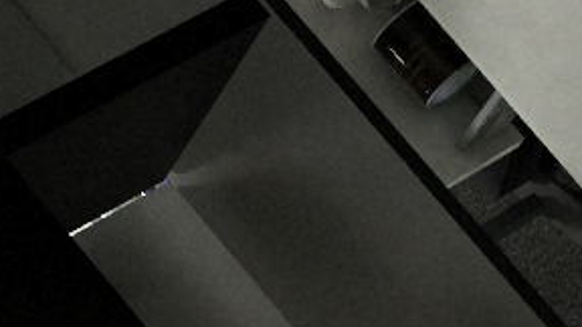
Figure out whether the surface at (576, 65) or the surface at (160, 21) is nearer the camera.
surface at (160, 21)

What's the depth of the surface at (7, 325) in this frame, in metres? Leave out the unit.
3.12

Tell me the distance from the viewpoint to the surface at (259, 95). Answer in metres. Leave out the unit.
3.32

